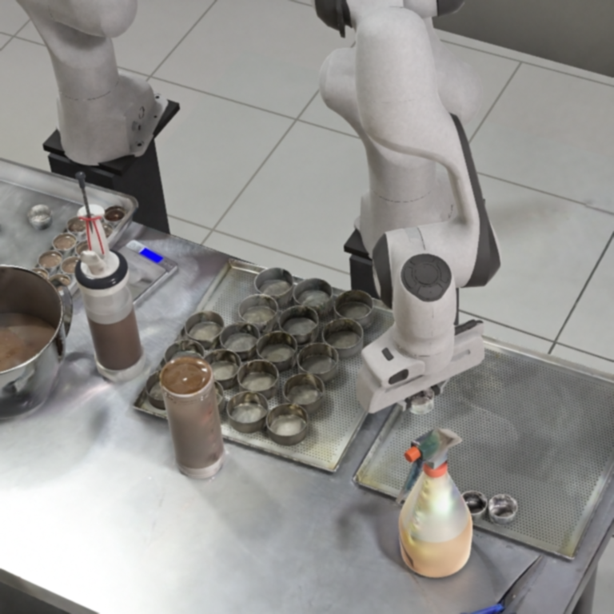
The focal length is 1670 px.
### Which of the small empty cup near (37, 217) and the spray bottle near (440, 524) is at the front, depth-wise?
the spray bottle

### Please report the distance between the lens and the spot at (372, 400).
2.39 metres

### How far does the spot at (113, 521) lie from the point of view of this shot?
2.48 metres

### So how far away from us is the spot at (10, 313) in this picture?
2.69 metres

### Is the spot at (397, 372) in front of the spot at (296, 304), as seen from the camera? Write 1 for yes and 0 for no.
1

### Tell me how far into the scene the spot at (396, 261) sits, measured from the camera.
2.32 metres

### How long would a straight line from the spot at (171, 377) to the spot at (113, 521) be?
0.25 metres

